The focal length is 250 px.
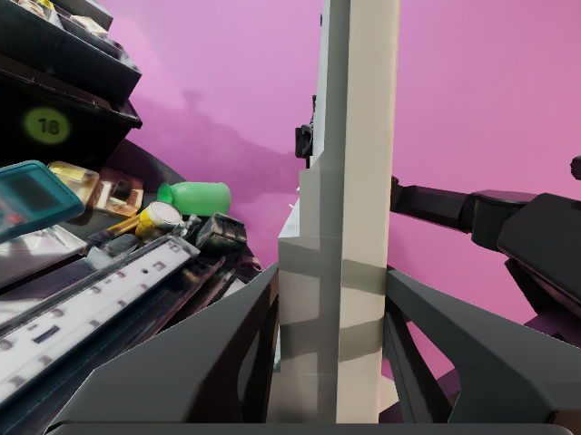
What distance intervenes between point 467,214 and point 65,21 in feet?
2.597

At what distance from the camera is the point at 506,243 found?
0.383 m

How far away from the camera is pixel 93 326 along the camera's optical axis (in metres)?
0.253

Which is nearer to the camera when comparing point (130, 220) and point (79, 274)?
point (79, 274)

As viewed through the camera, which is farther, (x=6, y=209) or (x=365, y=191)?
(x=6, y=209)

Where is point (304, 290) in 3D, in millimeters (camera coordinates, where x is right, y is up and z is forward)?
(6, -29, 100)

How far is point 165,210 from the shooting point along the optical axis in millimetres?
454

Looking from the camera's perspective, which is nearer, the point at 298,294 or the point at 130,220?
the point at 298,294

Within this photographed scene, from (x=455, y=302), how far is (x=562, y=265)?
0.377m

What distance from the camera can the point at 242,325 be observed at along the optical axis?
0.056 metres

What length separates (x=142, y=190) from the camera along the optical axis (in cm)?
52.8

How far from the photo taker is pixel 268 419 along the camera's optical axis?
111mm

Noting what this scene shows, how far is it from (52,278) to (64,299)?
0.269 ft

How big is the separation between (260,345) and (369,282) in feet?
0.149

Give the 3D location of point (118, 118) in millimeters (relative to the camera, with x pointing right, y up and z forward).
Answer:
(-288, 168, 448)

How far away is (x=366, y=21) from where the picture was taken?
0.078 metres

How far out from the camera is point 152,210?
43.0cm
